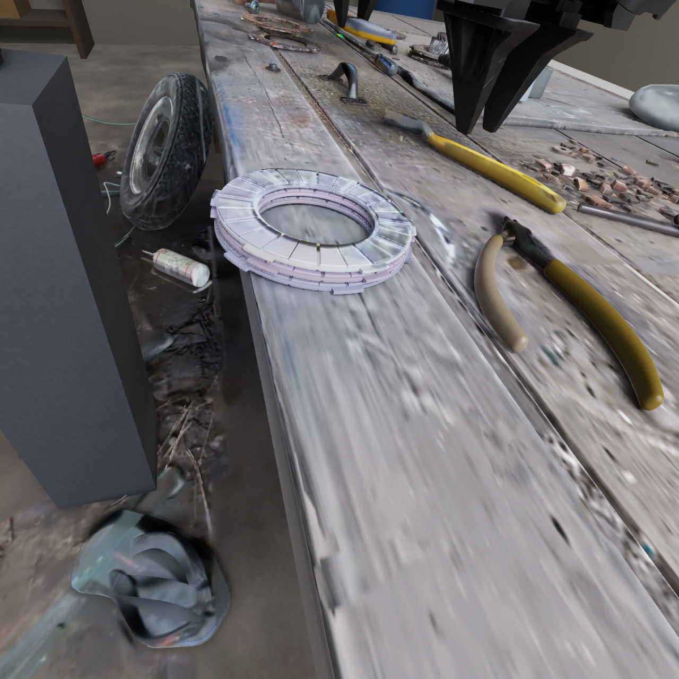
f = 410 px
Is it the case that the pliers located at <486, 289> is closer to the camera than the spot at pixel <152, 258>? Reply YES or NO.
YES
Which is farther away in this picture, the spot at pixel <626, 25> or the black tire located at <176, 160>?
the black tire located at <176, 160>
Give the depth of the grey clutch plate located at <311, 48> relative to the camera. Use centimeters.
54.1 centimeters
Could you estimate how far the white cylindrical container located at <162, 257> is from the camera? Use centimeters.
102.2 centimeters
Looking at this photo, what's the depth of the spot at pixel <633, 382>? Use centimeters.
16.2 centimeters
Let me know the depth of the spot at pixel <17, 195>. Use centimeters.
31.3 centimeters
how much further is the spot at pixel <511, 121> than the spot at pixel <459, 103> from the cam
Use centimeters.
14.6 centimeters
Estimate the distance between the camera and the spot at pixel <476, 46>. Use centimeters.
26.0 centimeters
